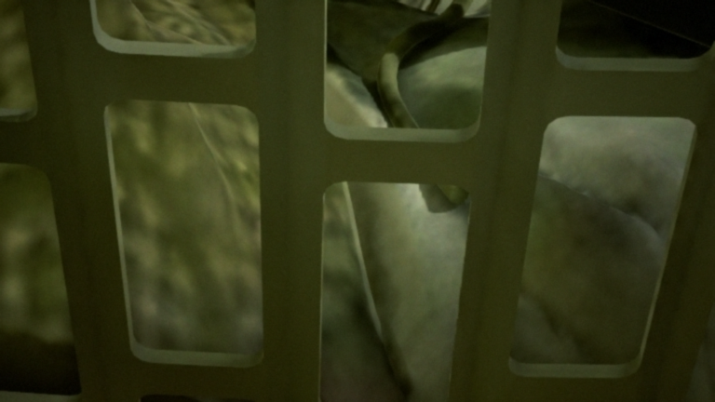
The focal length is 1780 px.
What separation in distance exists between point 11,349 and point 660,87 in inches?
5.25

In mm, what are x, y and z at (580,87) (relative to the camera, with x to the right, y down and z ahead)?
(32, -16, 260)

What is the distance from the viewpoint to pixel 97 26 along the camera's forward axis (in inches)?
10.13

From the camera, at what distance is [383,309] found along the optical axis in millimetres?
380

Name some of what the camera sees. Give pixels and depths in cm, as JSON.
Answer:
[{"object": "white laundry basket", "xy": [478, 369], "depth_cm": 31.0}]

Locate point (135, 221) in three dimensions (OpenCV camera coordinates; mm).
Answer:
(-42, 4, 337)

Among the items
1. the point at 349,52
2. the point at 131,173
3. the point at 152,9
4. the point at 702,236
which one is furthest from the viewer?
the point at 349,52

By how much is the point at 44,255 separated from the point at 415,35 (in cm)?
14.7

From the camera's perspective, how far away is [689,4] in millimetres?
403

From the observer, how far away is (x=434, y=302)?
1.213 feet

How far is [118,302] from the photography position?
299 millimetres

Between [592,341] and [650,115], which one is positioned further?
[592,341]

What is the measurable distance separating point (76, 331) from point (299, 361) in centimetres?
3.8

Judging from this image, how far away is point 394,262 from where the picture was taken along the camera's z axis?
383 millimetres

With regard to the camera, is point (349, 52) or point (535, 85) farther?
point (349, 52)

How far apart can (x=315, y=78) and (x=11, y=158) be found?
0.167 ft

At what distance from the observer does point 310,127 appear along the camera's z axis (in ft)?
0.876

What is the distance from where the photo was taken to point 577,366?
1.024 feet
